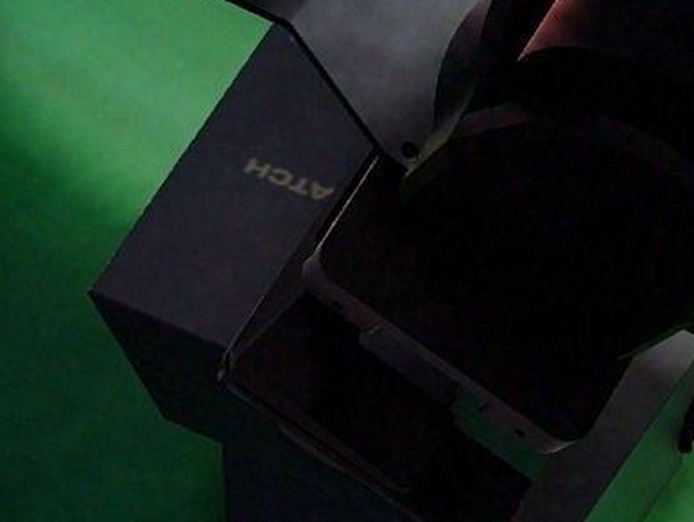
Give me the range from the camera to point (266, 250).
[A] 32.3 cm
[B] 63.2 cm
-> B
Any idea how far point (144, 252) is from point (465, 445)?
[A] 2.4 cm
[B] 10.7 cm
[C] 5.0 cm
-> B
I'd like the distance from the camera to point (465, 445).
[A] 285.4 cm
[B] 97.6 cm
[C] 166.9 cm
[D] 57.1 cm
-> D
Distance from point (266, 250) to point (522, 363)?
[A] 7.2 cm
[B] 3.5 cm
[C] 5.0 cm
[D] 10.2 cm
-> D
